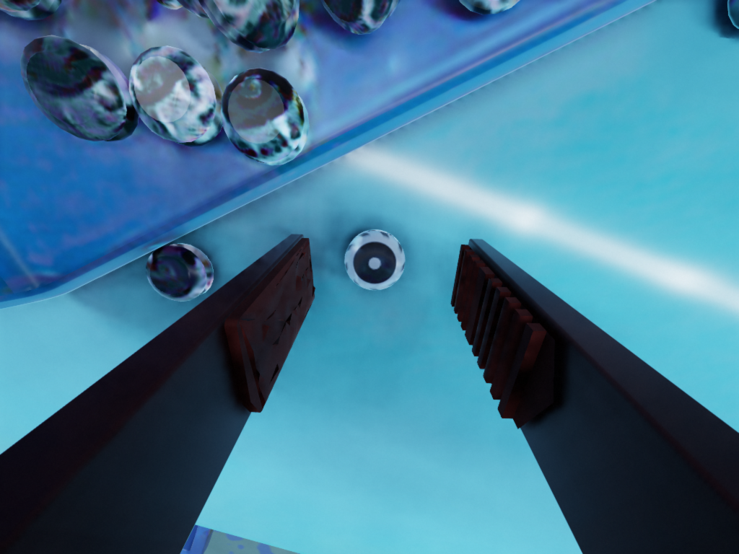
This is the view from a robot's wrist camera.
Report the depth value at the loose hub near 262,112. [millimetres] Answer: 66 millimetres
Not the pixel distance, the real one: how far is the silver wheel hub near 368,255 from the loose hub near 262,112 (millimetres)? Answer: 51 millimetres
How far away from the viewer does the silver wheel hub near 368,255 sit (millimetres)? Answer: 92 millimetres
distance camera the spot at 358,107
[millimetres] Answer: 76 millimetres
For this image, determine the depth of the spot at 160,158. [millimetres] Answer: 82 millimetres
